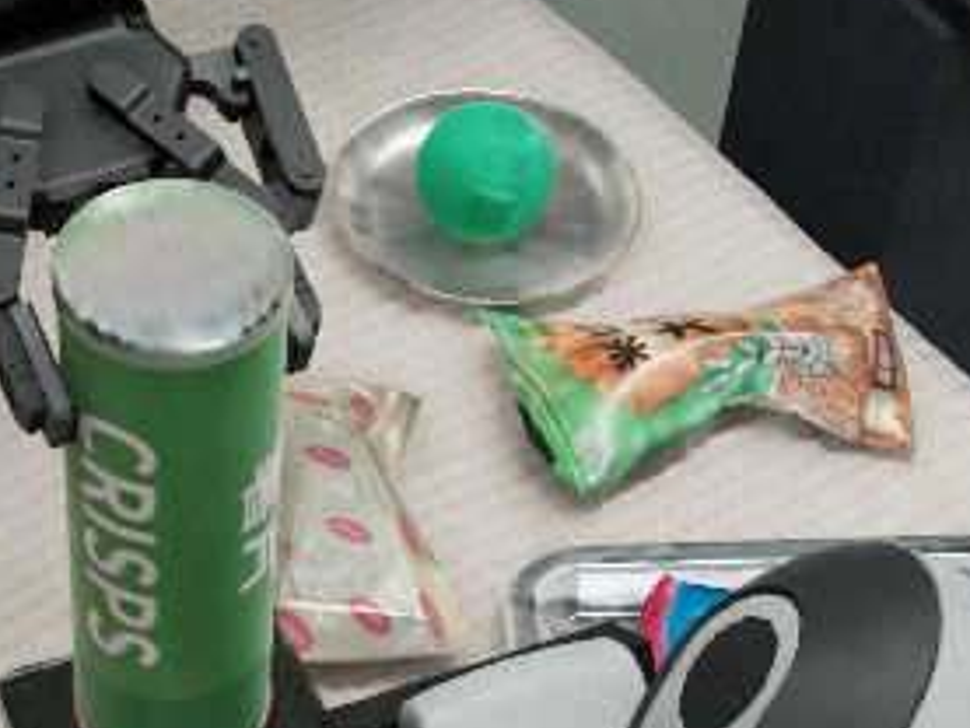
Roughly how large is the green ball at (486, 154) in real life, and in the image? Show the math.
True size ≈ 6.1 cm
Endpoints: (486, 102), (486, 241)
Size in pixels = 241 - 102 = 139 px
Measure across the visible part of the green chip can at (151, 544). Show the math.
True size ≈ 6.2 cm
Endpoints: (67, 544), (276, 544)
Size in pixels = 276 - 67 = 209 px
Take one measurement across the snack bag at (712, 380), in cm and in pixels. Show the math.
True size ≈ 16.7 cm
Endpoints: (518, 405), (902, 357)
Size in pixels = √((902 - 518)² + (405 - 357)²) = 387 px
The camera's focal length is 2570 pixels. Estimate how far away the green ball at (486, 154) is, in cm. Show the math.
Distance from the camera = focal length × true size / size in pixels = 2570 × 6.1 / 139 = 112.8 cm
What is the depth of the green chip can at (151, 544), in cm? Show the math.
Distance from the camera = focal length × true size / size in pixels = 2570 × 6.2 / 209 = 76.2 cm
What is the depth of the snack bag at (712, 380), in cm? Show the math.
Distance from the camera = focal length × true size / size in pixels = 2570 × 16.7 / 387 = 110.9 cm
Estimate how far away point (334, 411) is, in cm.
104.6
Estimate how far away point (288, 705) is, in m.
0.923
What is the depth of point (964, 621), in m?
0.581
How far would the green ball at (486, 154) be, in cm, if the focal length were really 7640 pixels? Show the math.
Distance from the camera = focal length × true size / size in pixels = 7640 × 6.1 / 139 = 335.3 cm
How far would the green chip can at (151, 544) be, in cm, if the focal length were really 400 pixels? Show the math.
Distance from the camera = focal length × true size / size in pixels = 400 × 6.2 / 209 = 11.9 cm
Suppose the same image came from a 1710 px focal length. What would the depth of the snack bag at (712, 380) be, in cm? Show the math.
Distance from the camera = focal length × true size / size in pixels = 1710 × 16.7 / 387 = 73.8 cm
